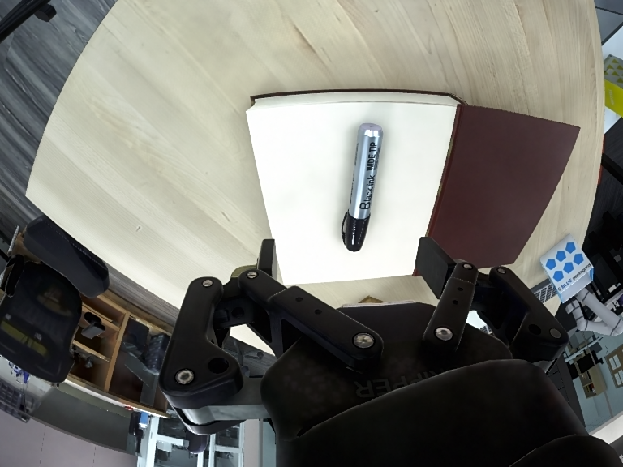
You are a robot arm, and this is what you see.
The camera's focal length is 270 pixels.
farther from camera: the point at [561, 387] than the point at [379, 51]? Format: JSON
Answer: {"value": true}
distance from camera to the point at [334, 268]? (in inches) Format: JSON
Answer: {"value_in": 13.6}
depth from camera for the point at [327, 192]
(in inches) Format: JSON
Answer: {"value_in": 10.3}
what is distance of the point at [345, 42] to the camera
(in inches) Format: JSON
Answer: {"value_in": 7.6}
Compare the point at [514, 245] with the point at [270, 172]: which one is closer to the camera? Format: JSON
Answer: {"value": "point at [270, 172]"}
